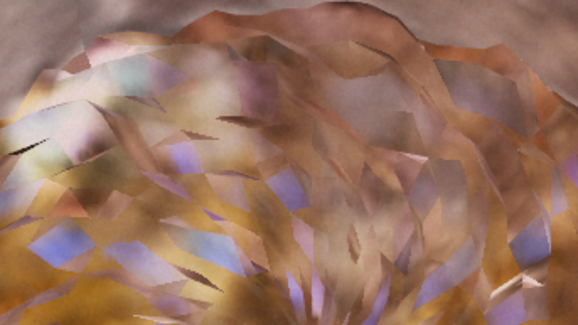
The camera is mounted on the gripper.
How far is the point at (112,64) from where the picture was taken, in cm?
9.9 cm
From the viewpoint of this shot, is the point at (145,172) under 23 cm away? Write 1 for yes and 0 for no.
1
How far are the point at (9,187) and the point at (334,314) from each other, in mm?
24 mm
